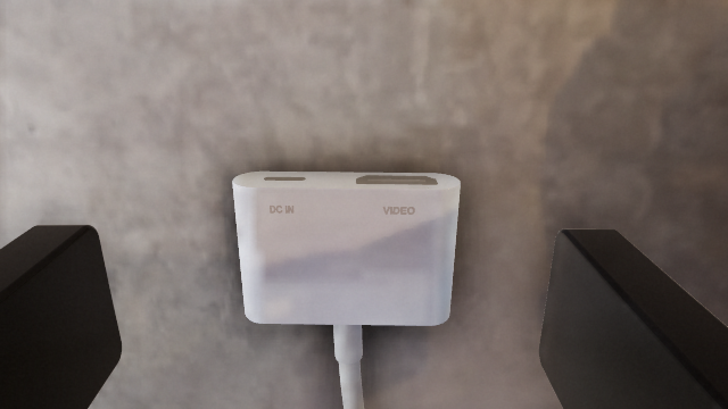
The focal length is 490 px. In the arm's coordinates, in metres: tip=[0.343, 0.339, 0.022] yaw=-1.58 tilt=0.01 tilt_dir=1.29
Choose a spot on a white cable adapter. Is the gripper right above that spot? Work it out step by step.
White cable adapter: pixel (365, 274)
Spot straight below the gripper: (338, 241)
Offset right in the picture ~ 0.005 m
Offset up in the picture ~ -0.006 m
Picture right, in the arm's axes = (cos(yaw), sin(yaw)) = (cos(-1.58), sin(-1.58)) = (-0.009, -1.000)
Picture up, in the arm's axes = (-sin(yaw), cos(yaw)) = (1.000, -0.009)
Move = offset right * picture right + offset up * picture up = 0.005 * (-0.009, -1.000) + (-0.006) * (1.000, -0.009) = (-0.006, -0.005) m
Goal = tip + move = (0.343, 0.339) + (-0.006, -0.005) = (0.337, 0.334) m
Length of the move = sqrt((-0.006)**2 + (-0.005)**2) = 0.008 m
Lined up (within 0.02 m)? 0.008 < 0.02, so yes
